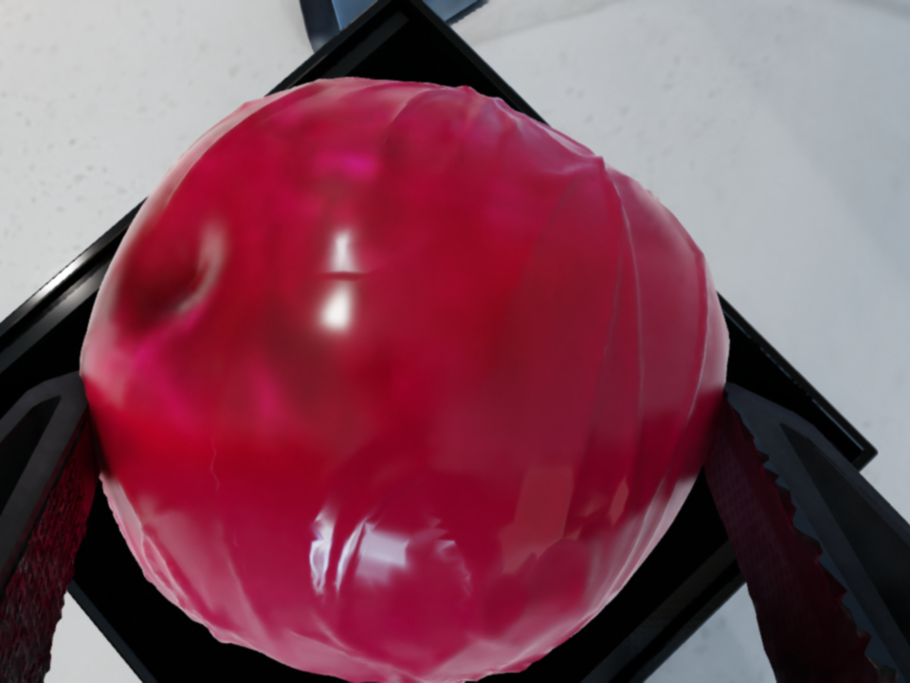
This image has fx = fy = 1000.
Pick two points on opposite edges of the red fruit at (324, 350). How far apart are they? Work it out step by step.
Physical size ≈ 6.8 cm
Endpoints: (122, 239), (662, 536)
Size in pixels = √((662 − 122)² + (536 − 239)²) = 616 px
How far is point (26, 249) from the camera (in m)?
0.355
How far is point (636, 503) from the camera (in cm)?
10.3
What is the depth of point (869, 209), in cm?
34.8
